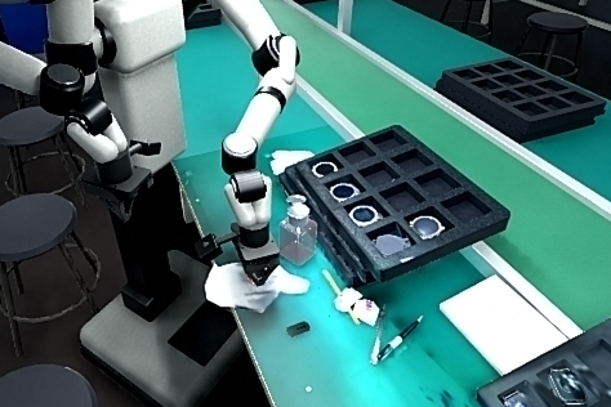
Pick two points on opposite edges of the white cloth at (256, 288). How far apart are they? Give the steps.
Actual span ≈ 17.5 cm
Edges: (206, 283), (295, 292)
Span in the image = sqrt((295 - 206)^2 + (292 - 283)^2) = 89 px
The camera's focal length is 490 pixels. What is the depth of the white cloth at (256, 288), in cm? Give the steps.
Depth = focal length * actual span / span in the image = 490 * 17.5 / 89 = 96.3 cm
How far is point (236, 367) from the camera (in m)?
1.532
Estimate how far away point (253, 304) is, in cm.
91.2
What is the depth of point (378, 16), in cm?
221.7
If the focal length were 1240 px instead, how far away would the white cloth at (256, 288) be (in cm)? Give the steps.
Depth = focal length * actual span / span in the image = 1240 * 17.5 / 89 = 243.8 cm
